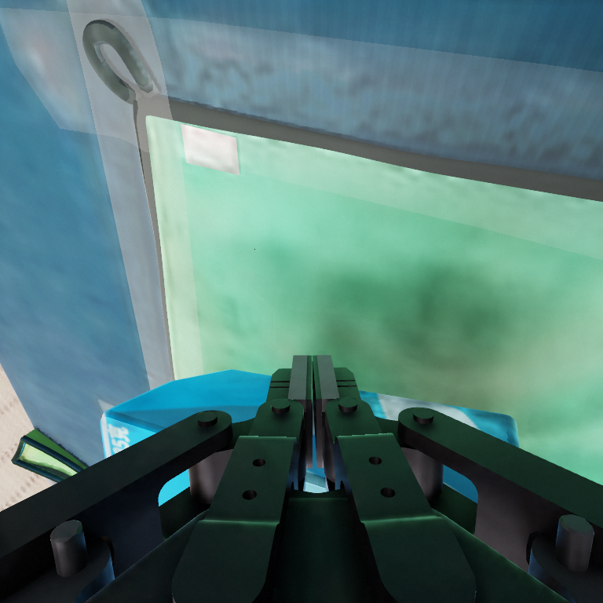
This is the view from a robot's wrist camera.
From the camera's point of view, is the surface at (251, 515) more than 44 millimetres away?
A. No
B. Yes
B.
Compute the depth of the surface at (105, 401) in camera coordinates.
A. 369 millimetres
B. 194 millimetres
A.
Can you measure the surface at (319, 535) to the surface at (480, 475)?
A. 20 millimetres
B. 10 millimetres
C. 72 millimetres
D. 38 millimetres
D.
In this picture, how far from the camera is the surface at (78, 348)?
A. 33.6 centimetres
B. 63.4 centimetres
A.
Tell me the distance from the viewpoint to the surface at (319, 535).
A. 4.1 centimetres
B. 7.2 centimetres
B.
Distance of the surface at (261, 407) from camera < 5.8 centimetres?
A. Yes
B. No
B.
